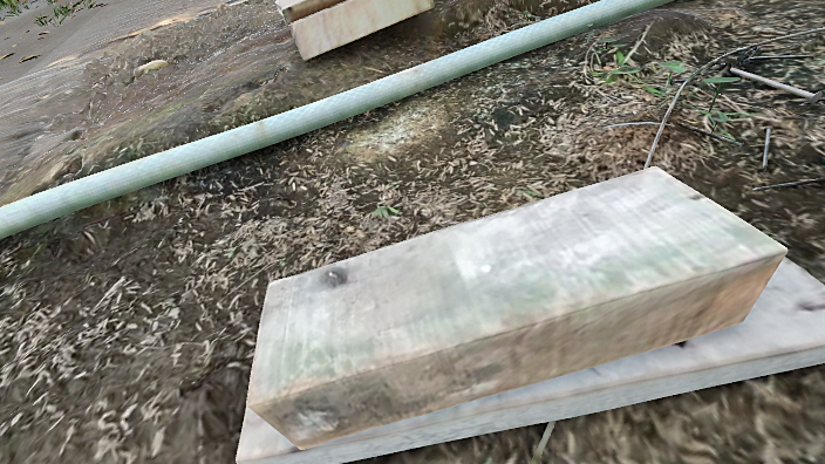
Q: Hey, how wide's the pale wooden block @ (641,298)? Measure in inches. Round it. Say it as you would aloud.
A: three inches
Q: How long is it, the pale wooden block @ (641,298)? Measure in inches. Round it. Say it as you would aloud.
A: seven inches
Q: distance from camera to the pale green hose? Measure in inches. Round it. Say it as you would aloud.
A: fifteen inches
Q: The long pale wooden board is how far from the camera? Measure in inches. Round it. Say it as you would aloud.
A: six inches
Q: Depth to the pale wooden block @ (641,298), please. Measure in inches. Round it. Say it as you would aloud.
A: five inches
